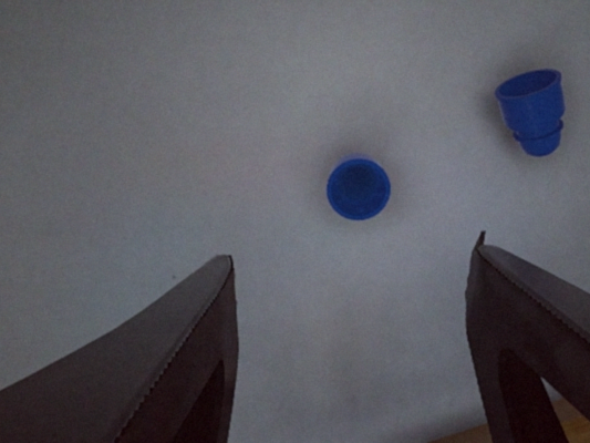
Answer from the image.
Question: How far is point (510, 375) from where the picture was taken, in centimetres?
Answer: 8.3 centimetres

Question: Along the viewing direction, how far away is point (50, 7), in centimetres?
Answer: 14.9 centimetres

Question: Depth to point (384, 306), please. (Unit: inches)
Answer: 6.8 inches

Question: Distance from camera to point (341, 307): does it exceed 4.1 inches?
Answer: yes

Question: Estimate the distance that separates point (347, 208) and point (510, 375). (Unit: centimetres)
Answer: 7.1 centimetres

